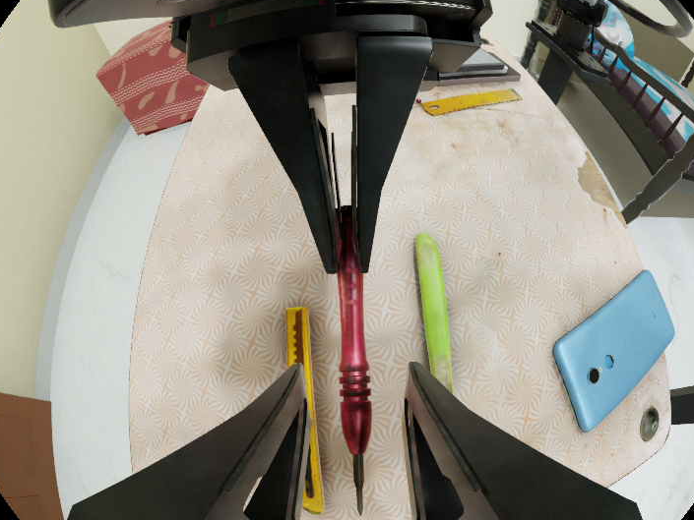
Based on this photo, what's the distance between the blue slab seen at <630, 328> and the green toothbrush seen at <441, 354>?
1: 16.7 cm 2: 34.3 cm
1: 16.7 cm
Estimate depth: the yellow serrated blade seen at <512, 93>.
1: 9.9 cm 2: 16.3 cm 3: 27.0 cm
3: 27.0 cm
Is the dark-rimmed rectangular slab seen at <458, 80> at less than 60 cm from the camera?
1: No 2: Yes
2: Yes
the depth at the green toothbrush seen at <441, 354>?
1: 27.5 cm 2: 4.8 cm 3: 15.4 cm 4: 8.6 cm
3: 15.4 cm
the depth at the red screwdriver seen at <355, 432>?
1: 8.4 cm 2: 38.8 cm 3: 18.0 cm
1: 8.4 cm
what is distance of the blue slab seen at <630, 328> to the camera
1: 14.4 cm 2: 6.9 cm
1: 14.4 cm
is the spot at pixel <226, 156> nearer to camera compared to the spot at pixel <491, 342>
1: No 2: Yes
1: No
